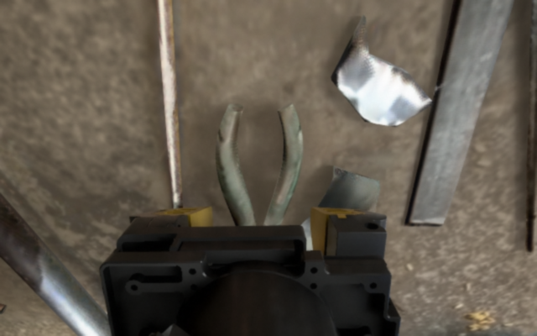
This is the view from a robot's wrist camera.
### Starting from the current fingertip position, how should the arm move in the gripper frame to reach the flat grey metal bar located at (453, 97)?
Right 11.5 cm, up 7.6 cm, forward 0.6 cm

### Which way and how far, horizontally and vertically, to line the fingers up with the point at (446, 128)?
Right 11.6 cm, up 5.7 cm

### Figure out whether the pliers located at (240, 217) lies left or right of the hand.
Left

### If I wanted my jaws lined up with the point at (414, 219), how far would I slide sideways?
Right 11.2 cm

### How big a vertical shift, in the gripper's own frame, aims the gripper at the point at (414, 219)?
Down 1.4 cm

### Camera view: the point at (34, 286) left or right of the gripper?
Left

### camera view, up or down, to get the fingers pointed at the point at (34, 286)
Down

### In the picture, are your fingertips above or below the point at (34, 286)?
Above

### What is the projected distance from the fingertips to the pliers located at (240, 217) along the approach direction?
0.9 cm

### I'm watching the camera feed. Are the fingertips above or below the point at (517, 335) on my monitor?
Above

